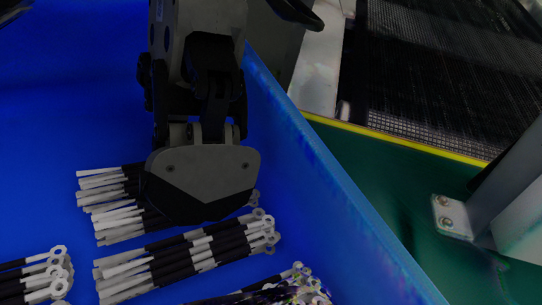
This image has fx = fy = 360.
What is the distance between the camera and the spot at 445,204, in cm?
Approximately 30.6 cm.
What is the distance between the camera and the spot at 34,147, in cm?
Approximately 26.5 cm.
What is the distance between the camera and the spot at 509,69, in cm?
Approximately 57.7 cm.
